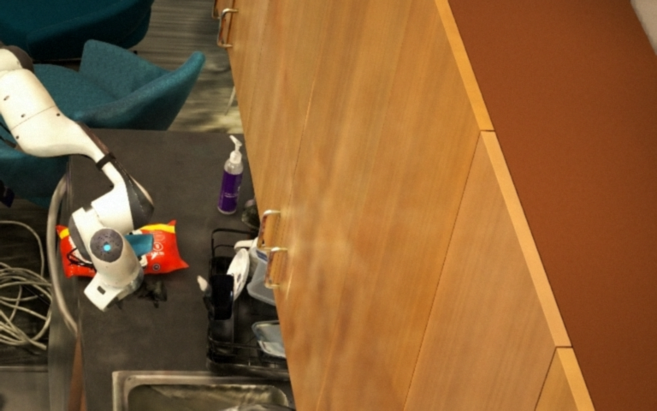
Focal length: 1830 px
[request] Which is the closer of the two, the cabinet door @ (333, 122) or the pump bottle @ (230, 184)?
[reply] The cabinet door.
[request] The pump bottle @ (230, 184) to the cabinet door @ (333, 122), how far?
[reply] Approximately 1.38 m.
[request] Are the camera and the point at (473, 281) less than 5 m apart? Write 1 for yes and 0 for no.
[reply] 1
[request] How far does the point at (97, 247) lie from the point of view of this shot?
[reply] Approximately 3.74 m.
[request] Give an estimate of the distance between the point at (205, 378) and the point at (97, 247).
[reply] Approximately 0.51 m.
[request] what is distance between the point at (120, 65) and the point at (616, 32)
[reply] Approximately 3.22 m.
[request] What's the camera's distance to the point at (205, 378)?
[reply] Approximately 4.10 m.
